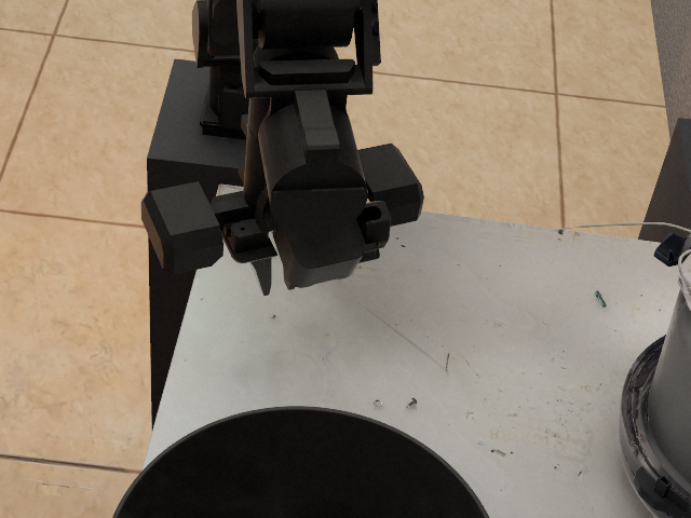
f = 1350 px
Distance from point (288,298) to point (459,295)?
1: 0.40 meters
2: 0.13 meters
3: 0.23 meters
2

Which is closer: point (288,298), point (666,193)?
1: point (288,298)
2: point (666,193)
1

Which sits further from the lens, point (690,5) or point (459,295)?
1: point (459,295)
2: point (690,5)
2

i need the depth for point (294,227)
1: 0.79 meters
2: 1.45 meters
1

what is distance of point (330,91) to the camera
1: 0.79 meters
2: 0.42 meters
3: 1.50 meters
4: 2.83 meters
1

Please compute the straight-line distance between point (690,5) and point (666,193).
1: 1.11 meters
2: 1.83 meters
3: 0.67 meters
1

Tell me how far into the scene point (660,362) sits, measured from the camera.
1: 1.73 meters
2: 2.44 meters
3: 1.23 meters
4: 0.87 meters
4

